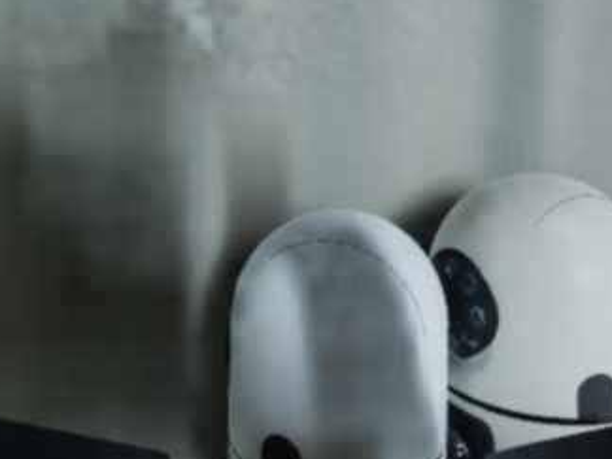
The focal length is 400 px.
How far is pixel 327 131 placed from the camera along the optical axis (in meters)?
0.161

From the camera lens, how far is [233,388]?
11.3 cm

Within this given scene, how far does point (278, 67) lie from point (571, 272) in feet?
0.399

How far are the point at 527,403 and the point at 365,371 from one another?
5.2 cm

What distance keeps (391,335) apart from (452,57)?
125 millimetres

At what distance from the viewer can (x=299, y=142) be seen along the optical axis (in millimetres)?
159

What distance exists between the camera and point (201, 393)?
15.9 centimetres

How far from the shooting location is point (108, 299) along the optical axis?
15.6 cm

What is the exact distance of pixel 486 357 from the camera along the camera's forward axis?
113 mm

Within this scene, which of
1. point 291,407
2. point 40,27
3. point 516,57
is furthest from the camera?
point 516,57

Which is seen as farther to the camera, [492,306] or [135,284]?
[135,284]

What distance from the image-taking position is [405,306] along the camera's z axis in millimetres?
97

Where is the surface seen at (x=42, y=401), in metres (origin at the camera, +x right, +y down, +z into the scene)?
(-0.096, 0.063, 0.151)

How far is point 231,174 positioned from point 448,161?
90 mm

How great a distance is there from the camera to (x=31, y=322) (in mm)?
148

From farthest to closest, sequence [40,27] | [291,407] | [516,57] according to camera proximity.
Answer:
[516,57] > [40,27] > [291,407]

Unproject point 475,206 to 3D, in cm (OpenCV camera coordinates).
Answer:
(5.4, -0.7, 12.2)

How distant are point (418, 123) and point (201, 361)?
12.9cm

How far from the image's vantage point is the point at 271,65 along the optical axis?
15.2cm

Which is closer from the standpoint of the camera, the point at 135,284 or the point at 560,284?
the point at 560,284

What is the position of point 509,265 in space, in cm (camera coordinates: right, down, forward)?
(5.7, 1.0, 10.7)

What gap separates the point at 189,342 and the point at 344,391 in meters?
0.085

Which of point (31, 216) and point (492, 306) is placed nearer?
point (492, 306)
